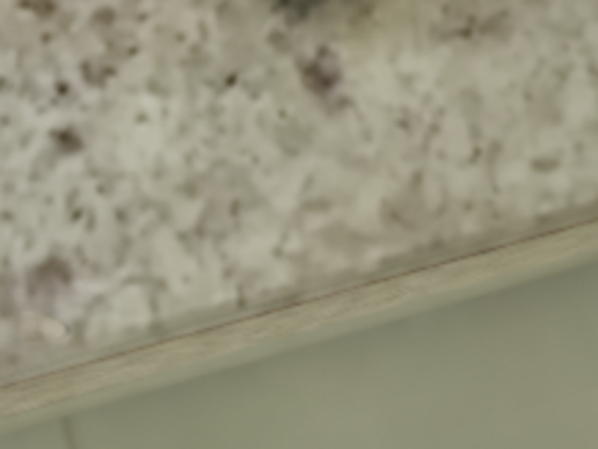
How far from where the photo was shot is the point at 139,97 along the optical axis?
0.26 m

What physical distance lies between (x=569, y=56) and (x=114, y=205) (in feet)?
0.27

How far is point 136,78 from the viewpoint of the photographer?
0.867 ft

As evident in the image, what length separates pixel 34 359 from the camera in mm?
253

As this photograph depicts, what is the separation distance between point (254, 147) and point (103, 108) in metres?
0.03

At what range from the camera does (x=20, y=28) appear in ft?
0.87

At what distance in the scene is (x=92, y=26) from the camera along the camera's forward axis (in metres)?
0.27

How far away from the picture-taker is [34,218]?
0.26 meters

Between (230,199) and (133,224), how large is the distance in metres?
0.02

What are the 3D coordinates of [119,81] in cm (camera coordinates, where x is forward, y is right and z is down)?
(26.4, -3.0, -2.4)

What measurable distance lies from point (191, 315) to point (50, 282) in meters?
0.02

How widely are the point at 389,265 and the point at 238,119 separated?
35 mm

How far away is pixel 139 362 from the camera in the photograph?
27.0 centimetres

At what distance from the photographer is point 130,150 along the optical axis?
0.26 m

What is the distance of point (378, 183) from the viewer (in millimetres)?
263

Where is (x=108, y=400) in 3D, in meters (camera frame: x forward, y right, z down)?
(1.108, -0.135, 0.125)

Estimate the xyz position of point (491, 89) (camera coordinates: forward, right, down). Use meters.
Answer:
(0.268, 0.032, -0.023)

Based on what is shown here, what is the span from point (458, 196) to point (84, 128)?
0.06 m
